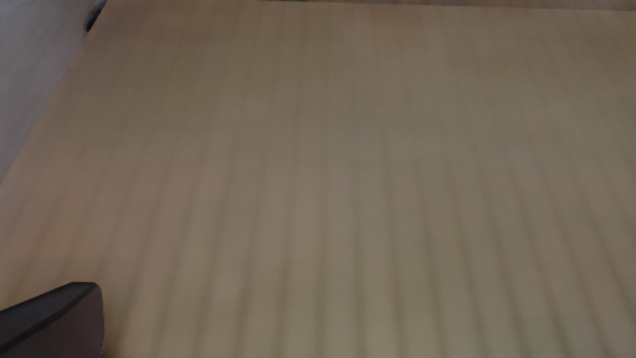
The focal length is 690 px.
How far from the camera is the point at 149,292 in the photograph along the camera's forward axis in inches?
4.80

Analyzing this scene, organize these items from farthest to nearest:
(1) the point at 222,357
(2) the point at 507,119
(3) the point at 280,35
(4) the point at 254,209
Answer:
(3) the point at 280,35 > (2) the point at 507,119 > (4) the point at 254,209 > (1) the point at 222,357

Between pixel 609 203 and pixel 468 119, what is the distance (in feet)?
0.124

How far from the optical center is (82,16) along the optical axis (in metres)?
0.341

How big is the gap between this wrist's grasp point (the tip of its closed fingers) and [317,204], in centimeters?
3.9

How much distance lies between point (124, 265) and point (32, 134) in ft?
0.163

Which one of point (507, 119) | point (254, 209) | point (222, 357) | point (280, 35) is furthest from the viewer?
point (280, 35)

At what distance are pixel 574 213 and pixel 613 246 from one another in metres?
0.011

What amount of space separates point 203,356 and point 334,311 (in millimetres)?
24

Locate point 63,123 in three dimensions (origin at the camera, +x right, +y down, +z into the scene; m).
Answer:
(-0.059, -0.013, 0.161)

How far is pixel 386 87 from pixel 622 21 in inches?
3.23

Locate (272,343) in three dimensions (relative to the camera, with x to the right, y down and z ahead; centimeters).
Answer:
(-0.7, 2.7, 11.4)

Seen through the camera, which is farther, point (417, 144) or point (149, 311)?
point (417, 144)

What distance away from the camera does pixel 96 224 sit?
13.5 centimetres

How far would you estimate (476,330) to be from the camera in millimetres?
117

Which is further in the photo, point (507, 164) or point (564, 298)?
point (507, 164)

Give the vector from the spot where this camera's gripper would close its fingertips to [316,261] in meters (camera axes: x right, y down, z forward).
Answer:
(-0.010, -0.007, 0.021)

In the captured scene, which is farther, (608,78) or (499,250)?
(608,78)

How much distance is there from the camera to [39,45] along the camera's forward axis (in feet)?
1.055

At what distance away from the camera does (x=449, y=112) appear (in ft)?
0.546

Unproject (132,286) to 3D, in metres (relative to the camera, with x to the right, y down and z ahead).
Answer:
(-0.033, 0.019, 0.123)

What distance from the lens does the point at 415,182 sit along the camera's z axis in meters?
0.146

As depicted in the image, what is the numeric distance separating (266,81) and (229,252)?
6.1 centimetres

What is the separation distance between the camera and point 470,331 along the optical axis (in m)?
0.116

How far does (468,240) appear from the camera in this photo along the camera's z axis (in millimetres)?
133

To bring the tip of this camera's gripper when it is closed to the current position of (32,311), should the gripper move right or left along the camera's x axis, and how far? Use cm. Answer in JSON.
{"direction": "left", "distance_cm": 4.7}
